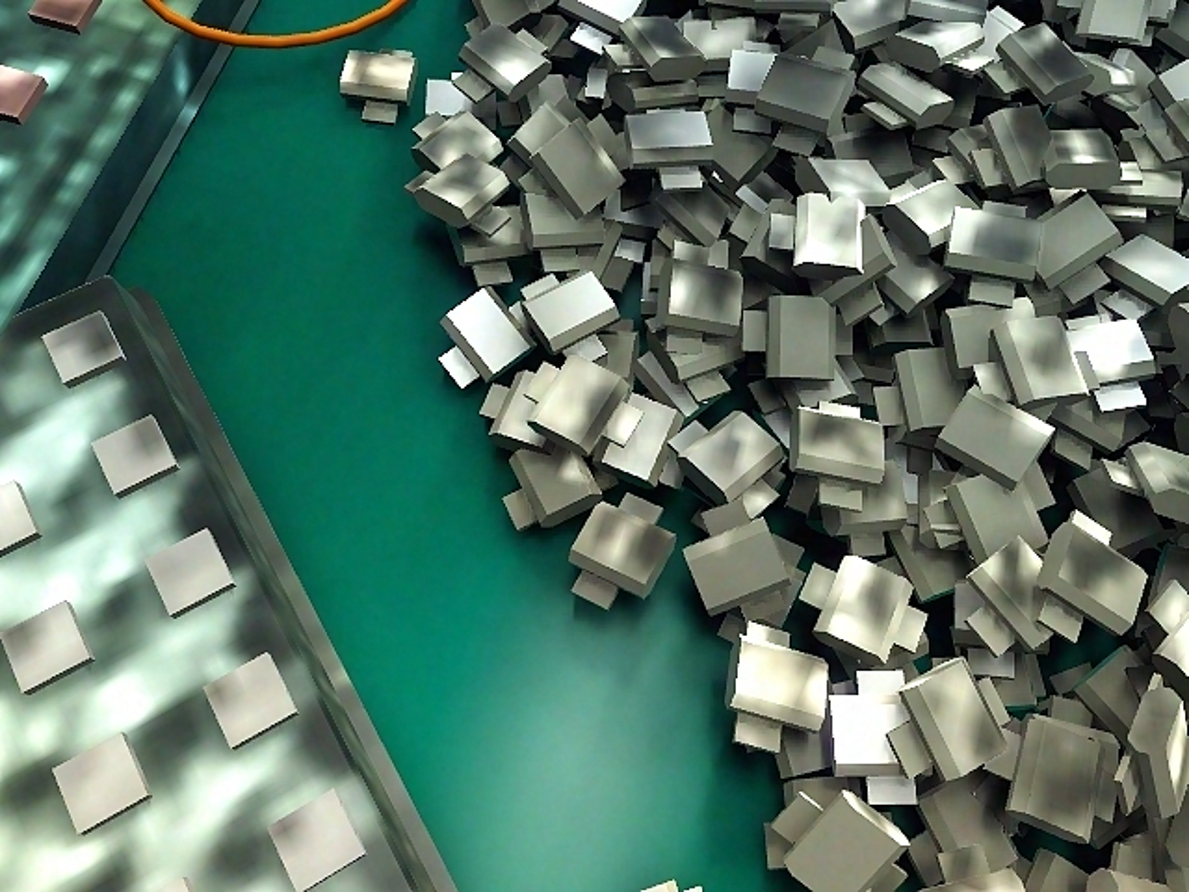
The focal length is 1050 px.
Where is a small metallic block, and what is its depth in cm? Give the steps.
Location: (825, 225)
Edge pixels: (769, 235), (860, 237)
Size in pixels = sqrt((860 - 769)^2 + (237 - 235)^2) = 91 px
Physical size ≈ 1.1 cm
Depth = focal length * physical size / size in pixels = 1050 * 1.1 / 91 = 12.7 cm
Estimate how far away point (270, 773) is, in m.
0.113
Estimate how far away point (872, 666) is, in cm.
12.1
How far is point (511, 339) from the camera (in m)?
0.137
